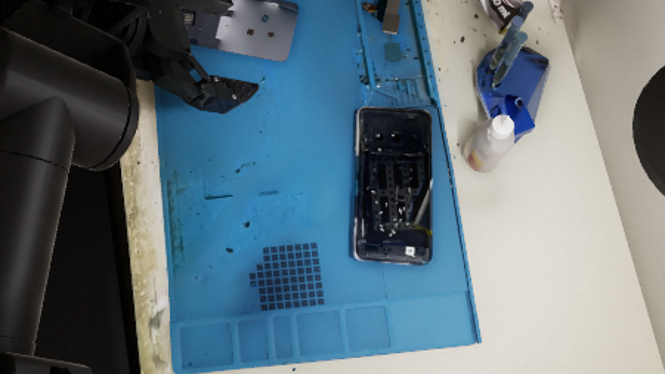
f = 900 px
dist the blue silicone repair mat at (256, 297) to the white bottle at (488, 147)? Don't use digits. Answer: Twenty-six centimetres
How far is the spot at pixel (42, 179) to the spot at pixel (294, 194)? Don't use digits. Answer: Thirty-three centimetres
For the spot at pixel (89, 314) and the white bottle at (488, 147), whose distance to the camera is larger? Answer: The spot at pixel (89, 314)
